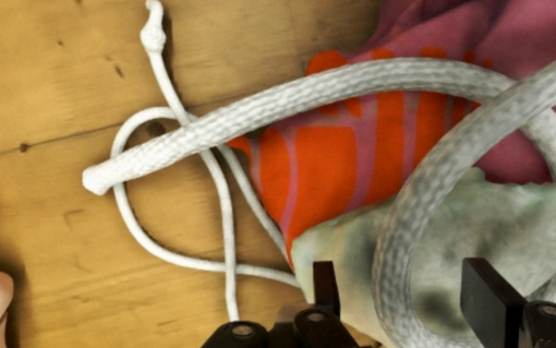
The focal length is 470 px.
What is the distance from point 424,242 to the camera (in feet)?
0.606

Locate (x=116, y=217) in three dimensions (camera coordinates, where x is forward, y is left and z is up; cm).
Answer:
(25.8, 8.8, -2.4)

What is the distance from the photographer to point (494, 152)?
0.203 m

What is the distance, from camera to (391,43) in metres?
0.190

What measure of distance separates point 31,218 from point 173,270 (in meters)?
0.082

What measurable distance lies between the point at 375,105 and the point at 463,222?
60 millimetres

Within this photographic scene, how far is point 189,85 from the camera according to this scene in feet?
0.790

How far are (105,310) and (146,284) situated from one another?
0.100 feet

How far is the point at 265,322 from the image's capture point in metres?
0.270

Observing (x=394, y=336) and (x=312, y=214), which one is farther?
(x=312, y=214)

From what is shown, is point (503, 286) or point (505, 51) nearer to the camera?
point (503, 286)

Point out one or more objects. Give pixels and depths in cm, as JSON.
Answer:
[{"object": "thick white rope", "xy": [437, 168], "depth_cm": 14.4}, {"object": "thin white rope", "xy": [228, 238], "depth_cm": 24.4}]

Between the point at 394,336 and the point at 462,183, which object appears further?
the point at 462,183

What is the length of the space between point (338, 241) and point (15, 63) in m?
0.181

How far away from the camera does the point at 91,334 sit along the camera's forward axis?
0.903 feet

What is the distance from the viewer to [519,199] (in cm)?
18.1

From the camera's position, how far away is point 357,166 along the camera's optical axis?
21.4 centimetres

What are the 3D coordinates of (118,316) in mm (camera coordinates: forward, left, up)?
(272, 93, -83)
